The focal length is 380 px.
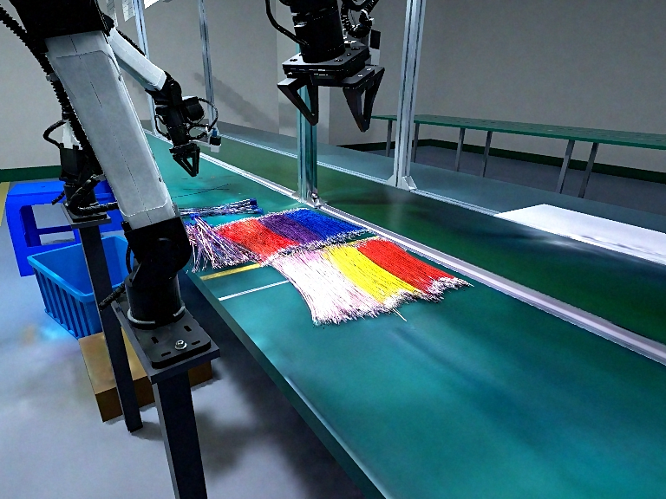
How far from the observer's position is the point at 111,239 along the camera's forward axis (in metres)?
1.990

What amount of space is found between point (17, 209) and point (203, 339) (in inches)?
88.82

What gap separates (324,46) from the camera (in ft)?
1.513

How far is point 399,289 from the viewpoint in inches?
24.57

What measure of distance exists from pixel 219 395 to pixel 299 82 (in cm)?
119.1

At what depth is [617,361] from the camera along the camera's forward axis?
1.595ft

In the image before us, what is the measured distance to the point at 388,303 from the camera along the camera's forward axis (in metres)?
0.588

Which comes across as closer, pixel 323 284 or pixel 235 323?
pixel 235 323

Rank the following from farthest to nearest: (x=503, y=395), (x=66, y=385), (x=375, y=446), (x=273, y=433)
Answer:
(x=66, y=385) > (x=273, y=433) > (x=503, y=395) > (x=375, y=446)

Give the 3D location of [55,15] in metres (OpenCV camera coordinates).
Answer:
(-0.240, -0.203, 0.329)

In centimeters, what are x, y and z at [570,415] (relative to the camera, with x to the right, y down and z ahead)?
(25.1, 17.6, 40.2)

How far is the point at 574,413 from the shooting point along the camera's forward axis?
0.405 meters

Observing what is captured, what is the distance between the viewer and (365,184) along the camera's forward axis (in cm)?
137.0

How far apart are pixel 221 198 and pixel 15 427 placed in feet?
3.298

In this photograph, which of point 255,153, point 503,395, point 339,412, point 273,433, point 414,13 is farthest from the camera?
point 255,153

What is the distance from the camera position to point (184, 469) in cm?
60.0

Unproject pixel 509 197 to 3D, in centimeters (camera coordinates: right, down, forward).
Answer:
(57.8, -16.9, 124.5)

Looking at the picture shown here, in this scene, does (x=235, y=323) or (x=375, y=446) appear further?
(x=235, y=323)

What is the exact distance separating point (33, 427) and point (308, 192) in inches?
46.03

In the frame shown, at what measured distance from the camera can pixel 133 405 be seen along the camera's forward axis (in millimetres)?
1189

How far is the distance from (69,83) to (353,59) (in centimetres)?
30.4

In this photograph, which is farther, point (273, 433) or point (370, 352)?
point (273, 433)

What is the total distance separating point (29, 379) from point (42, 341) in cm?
25.0
